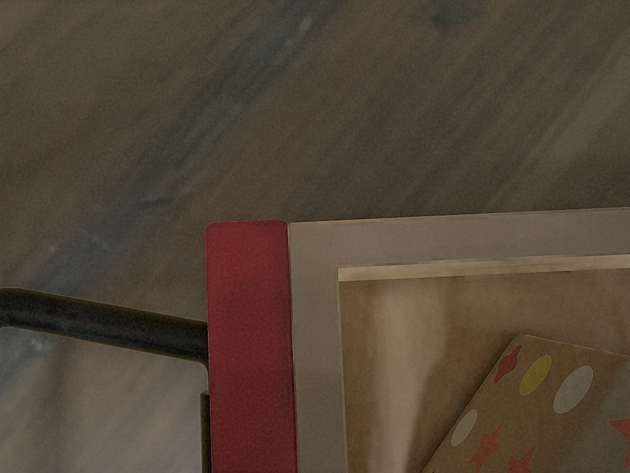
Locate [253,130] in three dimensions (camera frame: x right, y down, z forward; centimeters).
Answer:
(-1.7, -2.9, 15.9)

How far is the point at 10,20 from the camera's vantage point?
6.40 inches

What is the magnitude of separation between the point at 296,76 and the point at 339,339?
110 millimetres

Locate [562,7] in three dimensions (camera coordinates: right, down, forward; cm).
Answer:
(6.8, -6.3, 16.1)

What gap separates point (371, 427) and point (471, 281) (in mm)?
45

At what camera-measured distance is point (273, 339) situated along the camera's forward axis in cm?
6.5

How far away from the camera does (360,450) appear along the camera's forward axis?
0.147 m

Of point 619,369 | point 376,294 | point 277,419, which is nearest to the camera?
point 277,419

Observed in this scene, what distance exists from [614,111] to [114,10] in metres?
0.140

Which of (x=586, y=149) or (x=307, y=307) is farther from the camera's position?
(x=586, y=149)

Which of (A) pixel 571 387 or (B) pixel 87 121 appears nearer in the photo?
(A) pixel 571 387

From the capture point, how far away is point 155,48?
0.529 feet

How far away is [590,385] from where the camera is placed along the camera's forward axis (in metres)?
0.099

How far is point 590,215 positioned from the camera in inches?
2.59

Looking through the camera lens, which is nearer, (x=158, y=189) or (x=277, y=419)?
(x=277, y=419)

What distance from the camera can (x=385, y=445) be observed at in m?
0.147

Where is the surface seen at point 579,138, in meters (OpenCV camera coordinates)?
(0.071, -0.026, 0.158)

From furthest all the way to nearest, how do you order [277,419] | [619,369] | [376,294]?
[376,294] > [619,369] > [277,419]

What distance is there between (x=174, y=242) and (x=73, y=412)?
0.051 m

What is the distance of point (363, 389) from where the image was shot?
149 mm

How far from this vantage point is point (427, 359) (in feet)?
0.489

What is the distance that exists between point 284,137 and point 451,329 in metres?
0.067

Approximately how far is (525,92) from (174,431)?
130 millimetres
